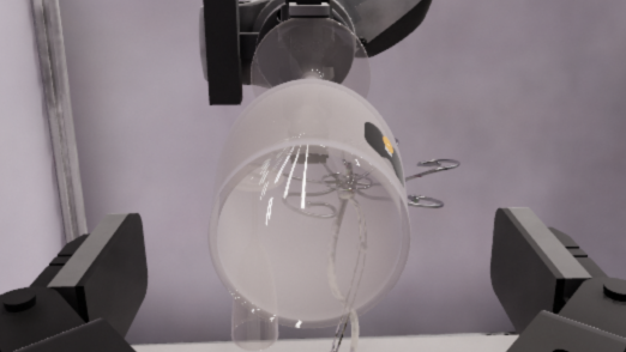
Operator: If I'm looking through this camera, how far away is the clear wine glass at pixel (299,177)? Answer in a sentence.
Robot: It's roughly 9 inches from the lens.
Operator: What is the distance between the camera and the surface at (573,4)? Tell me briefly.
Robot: Depth: 34 inches.
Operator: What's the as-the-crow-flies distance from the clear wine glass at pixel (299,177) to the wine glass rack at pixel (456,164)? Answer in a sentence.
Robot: They're about 17 inches apart.
